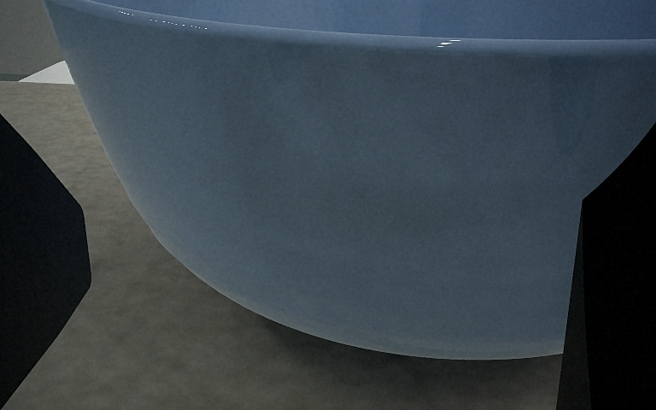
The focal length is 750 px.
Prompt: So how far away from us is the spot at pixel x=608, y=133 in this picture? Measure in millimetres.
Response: about 110 millimetres

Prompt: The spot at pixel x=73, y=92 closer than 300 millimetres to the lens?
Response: no

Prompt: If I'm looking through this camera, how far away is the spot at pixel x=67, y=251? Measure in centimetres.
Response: about 10 centimetres

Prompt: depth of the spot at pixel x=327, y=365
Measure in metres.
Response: about 0.18 metres

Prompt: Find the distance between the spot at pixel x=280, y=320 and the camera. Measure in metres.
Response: about 0.16 metres

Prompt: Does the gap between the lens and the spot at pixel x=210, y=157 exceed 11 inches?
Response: no

